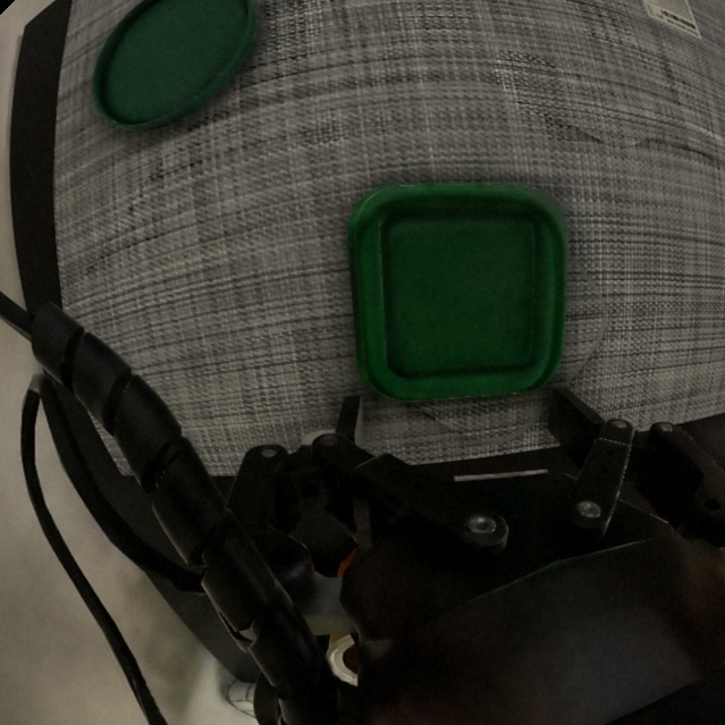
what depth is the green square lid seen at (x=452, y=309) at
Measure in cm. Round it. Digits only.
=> 14
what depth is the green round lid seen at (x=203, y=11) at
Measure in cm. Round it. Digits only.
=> 10
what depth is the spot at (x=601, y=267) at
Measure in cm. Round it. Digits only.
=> 13
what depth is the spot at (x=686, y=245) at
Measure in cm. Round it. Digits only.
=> 12
